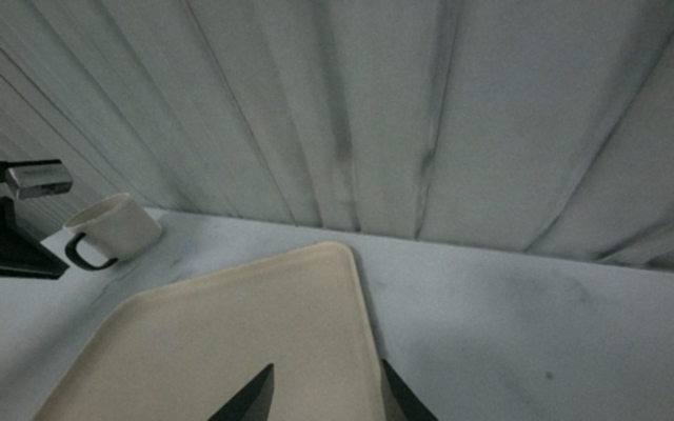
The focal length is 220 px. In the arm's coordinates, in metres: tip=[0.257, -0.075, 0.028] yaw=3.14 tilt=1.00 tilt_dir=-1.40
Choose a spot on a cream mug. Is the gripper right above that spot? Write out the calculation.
Cream mug: pixel (110, 237)
Spot straight below the gripper: below the picture
Offset right in the picture ≈ -0.381 m
Offset up in the picture ≈ 0.228 m
Picture right, in the arm's axes = (cos(yaw), sin(yaw)) = (cos(3.14), sin(3.14)) = (-1.000, 0.002)
Picture up, in the arm's axes = (-sin(yaw), cos(yaw)) = (-0.002, -1.000)
Move = offset right × picture right + offset up × picture up = -0.381 × (-1.000, 0.002) + 0.228 × (-0.002, -1.000) = (0.381, -0.229) m
Target = tip + move = (0.257, -0.075) + (0.381, -0.229) = (0.638, -0.304) m
Length of the move = √(0.381² + (-0.229)²) = 0.445 m
Lined up (within 0.02 m)? 0.445 ≥ 0.02, so no
